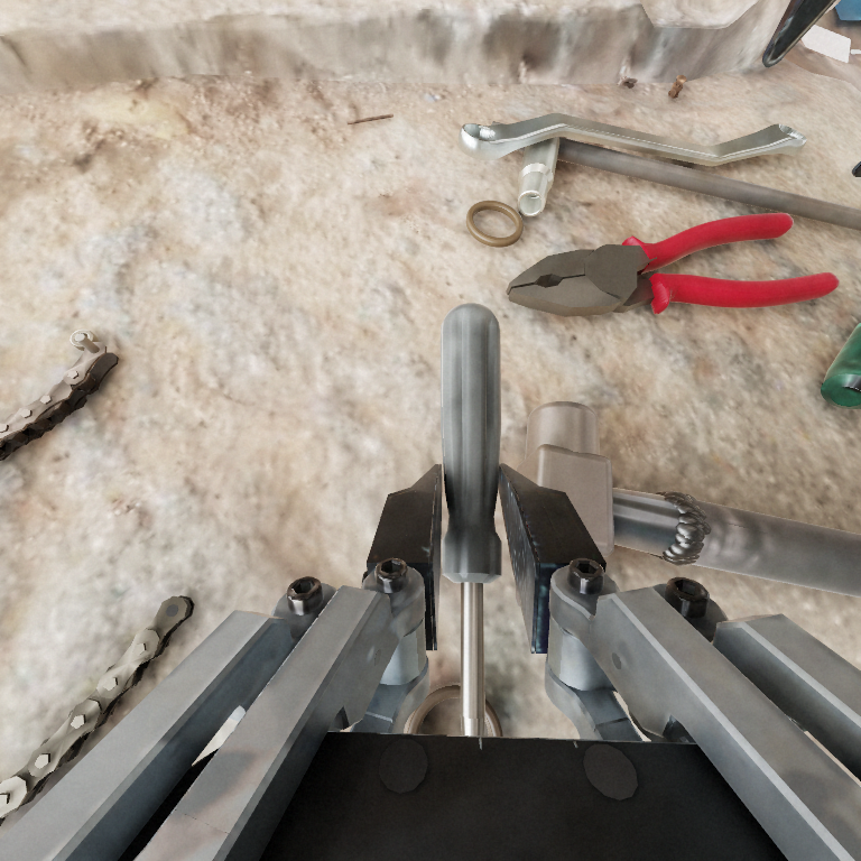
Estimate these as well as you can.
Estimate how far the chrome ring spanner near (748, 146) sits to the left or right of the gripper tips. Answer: It's 19.7 centimeters right.
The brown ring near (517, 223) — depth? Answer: Estimated at 23.0 centimeters.
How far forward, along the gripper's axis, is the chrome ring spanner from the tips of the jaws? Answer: Around 21.5 centimeters to go.
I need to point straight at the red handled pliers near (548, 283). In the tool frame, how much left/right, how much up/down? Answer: The gripper should go 4.5 centimeters right and 6.0 centimeters up.
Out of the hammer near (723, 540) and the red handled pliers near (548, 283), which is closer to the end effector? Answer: The hammer is the closer one.
